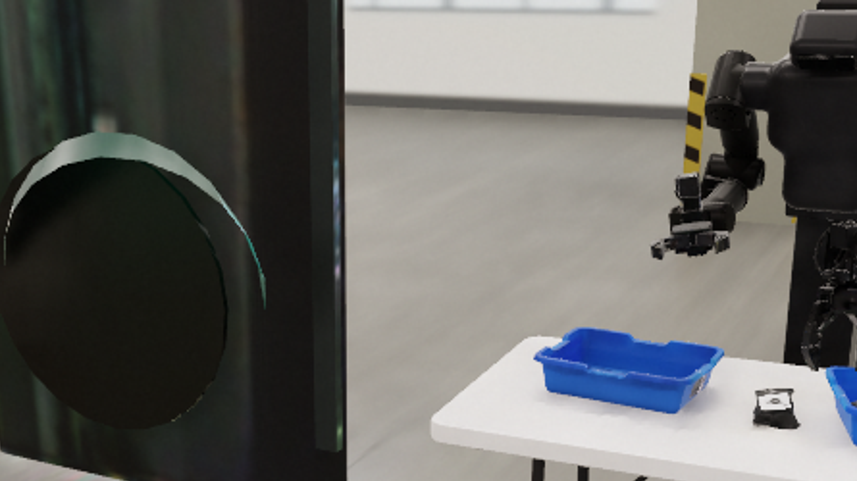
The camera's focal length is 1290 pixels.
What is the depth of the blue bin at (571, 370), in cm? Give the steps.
Real span ≈ 34.4 cm
Opposite edges: (533, 355), (708, 382)
Apparent span = √((708 − 533)² + (382 − 355)²) = 177 px
Distance from the camera = focal length × real span / apparent span = 1290 × 34.4 / 177 = 250.7 cm
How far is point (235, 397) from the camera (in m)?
1.045
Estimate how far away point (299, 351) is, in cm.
103.7
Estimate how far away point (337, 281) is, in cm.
101.9
